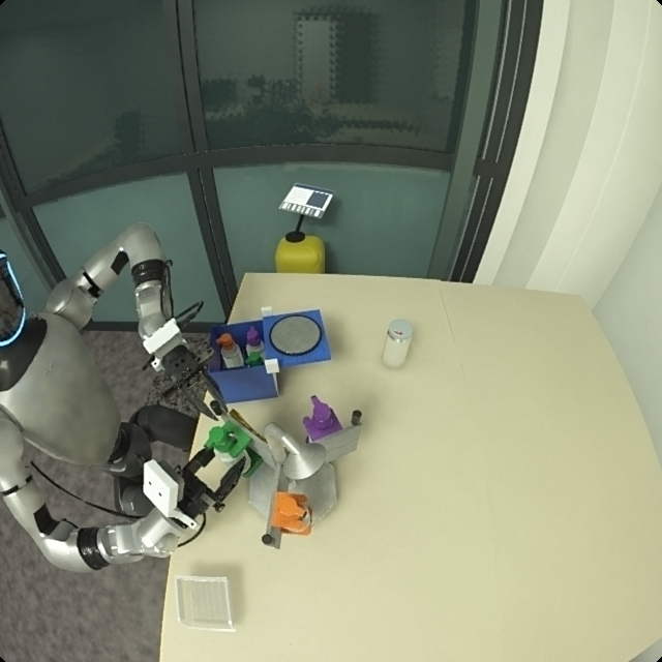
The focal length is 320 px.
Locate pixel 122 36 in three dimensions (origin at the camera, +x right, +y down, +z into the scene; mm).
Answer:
(-758, -1071, 623)

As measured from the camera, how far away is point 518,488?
0.517m

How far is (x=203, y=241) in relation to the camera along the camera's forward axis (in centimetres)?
136.2

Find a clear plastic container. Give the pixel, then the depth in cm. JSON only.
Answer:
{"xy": [198, 604], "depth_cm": 37.1}

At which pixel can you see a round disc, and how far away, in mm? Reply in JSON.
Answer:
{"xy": [284, 334], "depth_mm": 616}

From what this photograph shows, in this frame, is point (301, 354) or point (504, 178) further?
point (504, 178)

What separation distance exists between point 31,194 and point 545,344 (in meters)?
2.290

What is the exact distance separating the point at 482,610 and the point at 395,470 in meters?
0.333

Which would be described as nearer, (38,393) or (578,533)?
(38,393)

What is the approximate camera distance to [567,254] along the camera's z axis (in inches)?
40.51

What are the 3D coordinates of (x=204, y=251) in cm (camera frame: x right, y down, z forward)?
(-60.1, -37.6, 140.6)

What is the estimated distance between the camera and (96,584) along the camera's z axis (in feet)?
2.698

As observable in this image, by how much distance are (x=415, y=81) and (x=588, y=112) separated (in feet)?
1.993

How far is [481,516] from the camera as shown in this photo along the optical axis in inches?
19.20

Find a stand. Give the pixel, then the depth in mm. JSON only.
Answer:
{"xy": [304, 469], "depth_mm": 287}

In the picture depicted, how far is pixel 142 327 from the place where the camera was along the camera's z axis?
0.441m

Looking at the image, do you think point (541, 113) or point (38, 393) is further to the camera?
point (541, 113)

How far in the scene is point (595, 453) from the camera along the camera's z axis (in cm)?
54.4

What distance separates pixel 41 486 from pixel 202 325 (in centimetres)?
137.5

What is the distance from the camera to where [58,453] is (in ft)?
1.266

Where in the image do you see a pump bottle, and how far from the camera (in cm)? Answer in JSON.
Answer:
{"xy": [221, 449], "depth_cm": 38.8}
